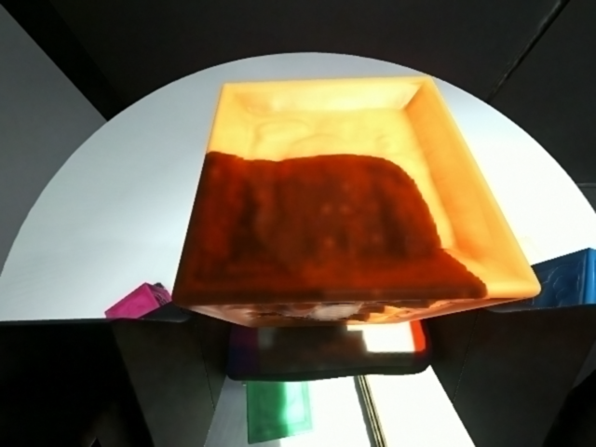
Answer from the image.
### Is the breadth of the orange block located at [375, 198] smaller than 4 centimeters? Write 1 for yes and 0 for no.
0

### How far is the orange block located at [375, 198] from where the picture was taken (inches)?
1.7 inches, roughly.

